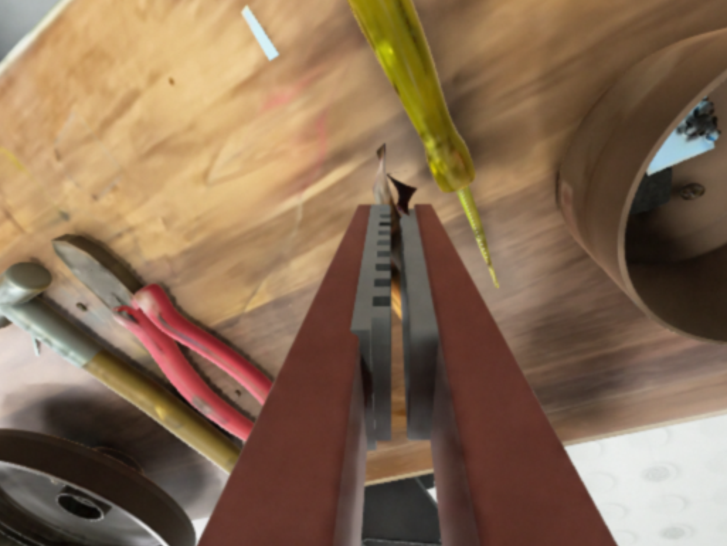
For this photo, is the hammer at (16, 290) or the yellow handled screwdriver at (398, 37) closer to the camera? the yellow handled screwdriver
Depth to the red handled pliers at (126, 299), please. 214 mm
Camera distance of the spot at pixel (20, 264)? 221 mm
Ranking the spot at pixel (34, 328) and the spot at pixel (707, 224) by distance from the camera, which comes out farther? the spot at pixel (34, 328)
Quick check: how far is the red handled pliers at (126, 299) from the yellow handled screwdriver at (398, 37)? 209 mm
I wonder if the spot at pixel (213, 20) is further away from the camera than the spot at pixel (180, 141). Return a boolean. false
